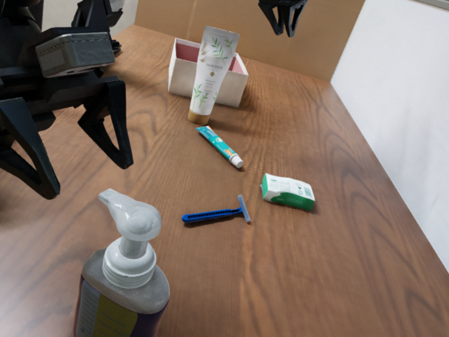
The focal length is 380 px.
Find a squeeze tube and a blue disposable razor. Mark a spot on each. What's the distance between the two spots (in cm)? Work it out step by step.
Squeeze tube: at (211, 50), depth ≈ 78.5 cm
Blue disposable razor: at (201, 217), depth ≈ 55.8 cm
Difference in the image plane ≈ 29.8 cm
Depth difference = 78.5 − 55.8 = 22.7 cm
Total distance = √(difference in the image plane² + depth difference²) = √(29.8² + 22.7²) = 37.5 cm
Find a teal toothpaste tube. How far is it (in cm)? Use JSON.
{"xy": [216, 143], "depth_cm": 76.3}
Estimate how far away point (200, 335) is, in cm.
40.6
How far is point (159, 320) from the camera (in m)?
0.325
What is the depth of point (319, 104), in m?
1.214
